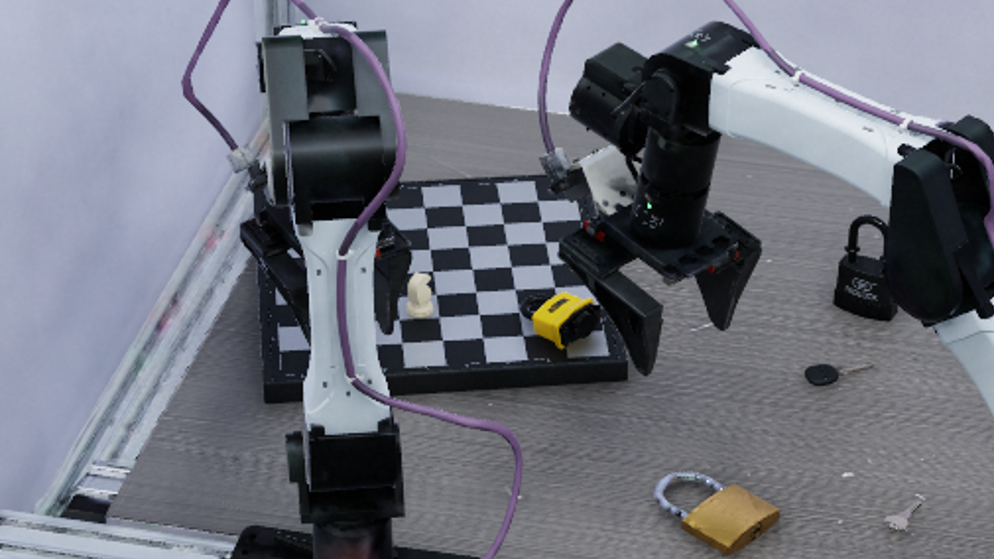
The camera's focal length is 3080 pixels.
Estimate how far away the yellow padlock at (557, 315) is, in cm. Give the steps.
Physical size ≈ 4.6 cm
Endpoints: (543, 336), (572, 295)
Size in the image = √((572 − 543)² + (336 − 295)²) = 50 px
Depth = focal length × physical size / size in the image = 3080 × 4.6 / 50 = 283.4 cm
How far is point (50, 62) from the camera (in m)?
2.517
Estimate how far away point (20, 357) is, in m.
2.538
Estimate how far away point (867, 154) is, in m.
2.240
